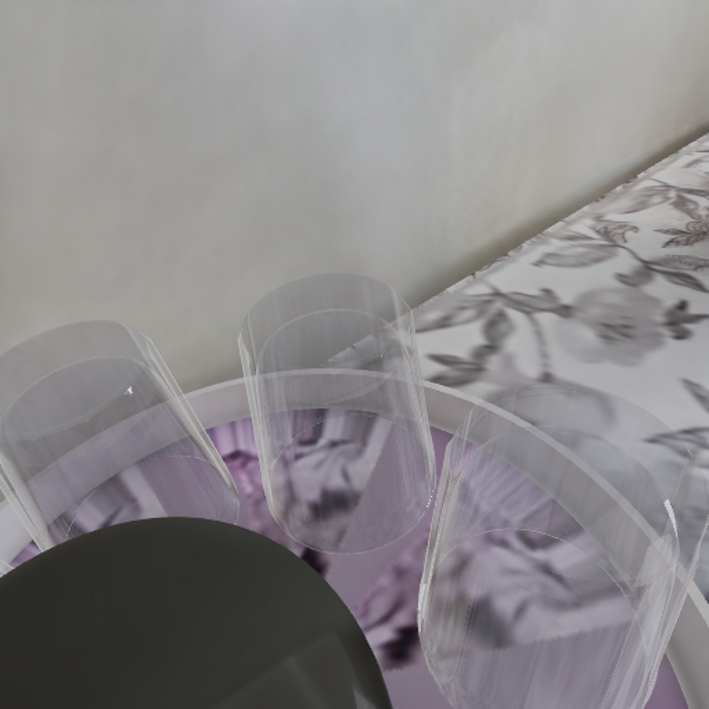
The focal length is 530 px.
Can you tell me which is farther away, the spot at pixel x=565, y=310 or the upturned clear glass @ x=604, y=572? spot at pixel x=565, y=310
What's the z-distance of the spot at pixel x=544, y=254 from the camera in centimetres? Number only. 37.6
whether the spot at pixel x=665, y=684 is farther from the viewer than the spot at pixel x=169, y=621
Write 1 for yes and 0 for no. 1
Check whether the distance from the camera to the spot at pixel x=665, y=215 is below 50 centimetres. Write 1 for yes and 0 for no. 1
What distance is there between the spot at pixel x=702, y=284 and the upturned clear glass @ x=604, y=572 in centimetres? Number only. 29.2
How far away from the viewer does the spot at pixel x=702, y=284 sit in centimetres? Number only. 33.2
